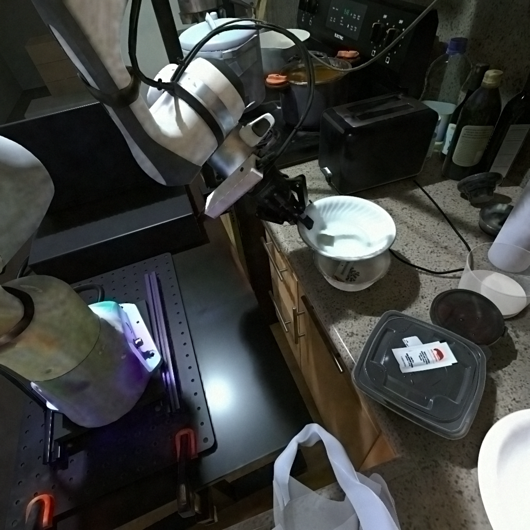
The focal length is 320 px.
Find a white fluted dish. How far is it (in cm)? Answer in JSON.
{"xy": [350, 233], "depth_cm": 64.7}
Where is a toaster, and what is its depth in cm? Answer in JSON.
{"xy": [352, 148], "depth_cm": 74.9}
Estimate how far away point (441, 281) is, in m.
0.650
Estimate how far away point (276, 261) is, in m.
1.104
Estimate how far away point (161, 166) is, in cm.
41.0
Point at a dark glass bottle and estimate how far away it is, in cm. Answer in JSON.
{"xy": [475, 113], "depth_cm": 73.6}
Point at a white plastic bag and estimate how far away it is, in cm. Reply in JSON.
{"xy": [364, 492], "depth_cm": 35.4}
